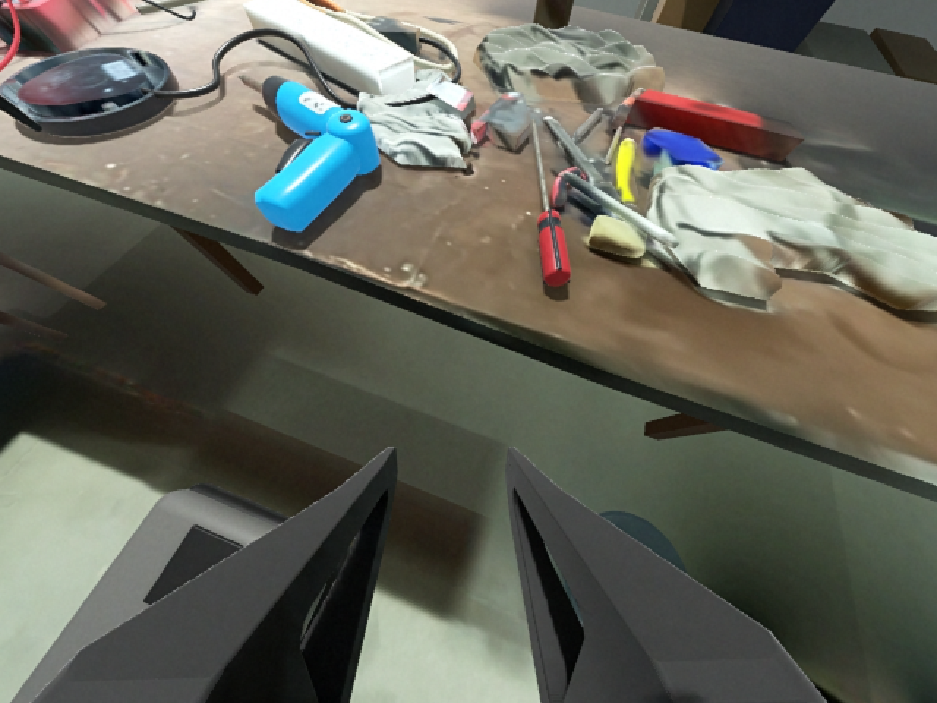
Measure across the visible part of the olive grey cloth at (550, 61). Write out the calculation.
True size ≈ 25.0 cm
Edge pixels: (474, 54), (664, 72)
Size in the image = √((664 - 474)² + (72 - 54)²) = 191 px
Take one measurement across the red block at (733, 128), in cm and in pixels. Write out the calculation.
True size ≈ 19.5 cm
Edge pixels: (632, 104), (799, 144)
Size in the image = √((799 - 632)² + (144 - 104)²) = 172 px
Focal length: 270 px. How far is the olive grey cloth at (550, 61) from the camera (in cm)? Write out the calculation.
Depth = focal length × true size / size in the image = 270 × 25.0 / 191 = 35.3 cm
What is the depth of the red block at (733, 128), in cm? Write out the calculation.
Depth = focal length × true size / size in the image = 270 × 19.5 / 172 = 30.6 cm
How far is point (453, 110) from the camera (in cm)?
31.7
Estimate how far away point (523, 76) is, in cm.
34.6
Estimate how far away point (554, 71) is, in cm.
34.2
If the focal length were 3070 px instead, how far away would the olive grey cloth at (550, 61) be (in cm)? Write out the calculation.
Depth = focal length × true size / size in the image = 3070 × 25.0 / 191 = 401.8 cm
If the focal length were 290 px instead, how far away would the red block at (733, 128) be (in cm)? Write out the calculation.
Depth = focal length × true size / size in the image = 290 × 19.5 / 172 = 32.9 cm
